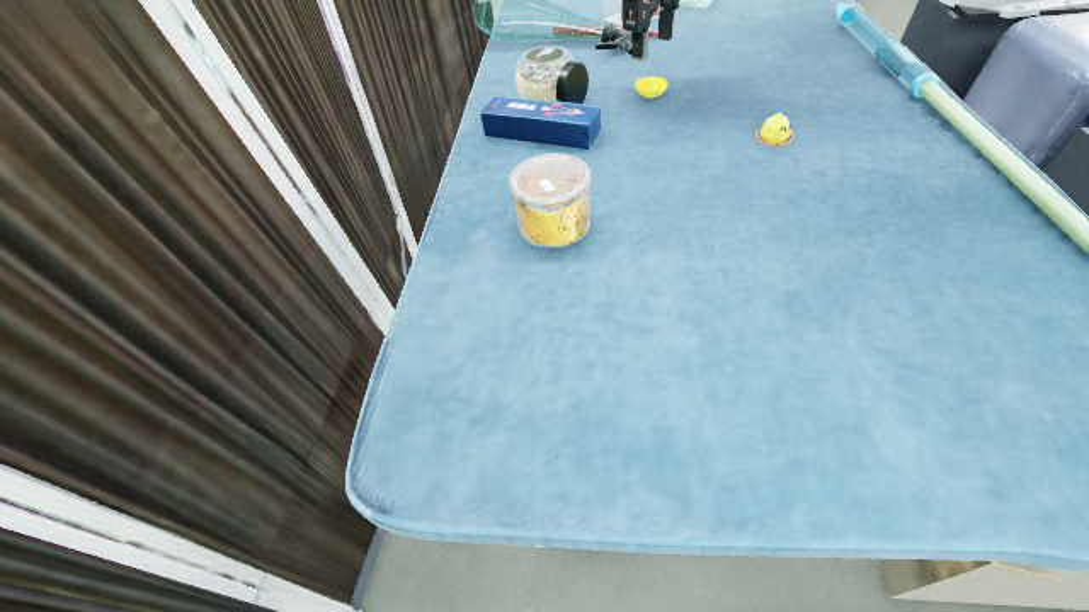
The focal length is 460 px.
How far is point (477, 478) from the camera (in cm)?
34.9
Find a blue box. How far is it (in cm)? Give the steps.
Pixel: (540, 123)
Edge pixels: (480, 115), (600, 128)
Size in pixels = √((600 − 480)² + (128 − 115)²) = 121 px
Real size ≈ 17.1 cm
Distance = focal length × real size ÷ size in pixels = 460 × 17.1 ÷ 121 = 65.0 cm
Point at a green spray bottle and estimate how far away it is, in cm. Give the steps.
Pixel: (509, 16)
Edge pixels: (475, 21), (595, 21)
Size in pixels = 595 − 475 = 120 px
Real size ≈ 22.4 cm
Distance = focal length × real size ÷ size in pixels = 460 × 22.4 ÷ 120 = 85.9 cm
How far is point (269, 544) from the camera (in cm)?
68.8
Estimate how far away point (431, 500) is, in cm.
34.1
